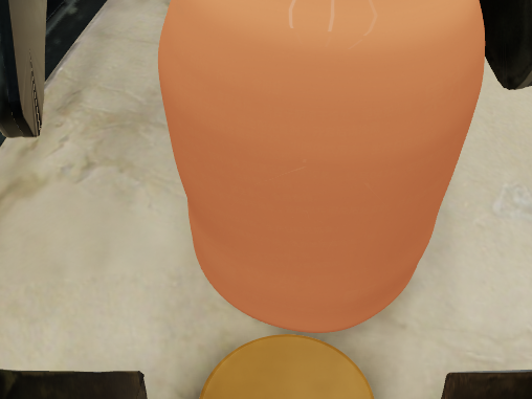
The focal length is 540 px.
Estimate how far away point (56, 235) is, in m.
0.153
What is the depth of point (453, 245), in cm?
15.0
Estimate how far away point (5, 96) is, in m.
0.078
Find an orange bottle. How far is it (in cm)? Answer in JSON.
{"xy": [287, 103], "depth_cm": 7.7}
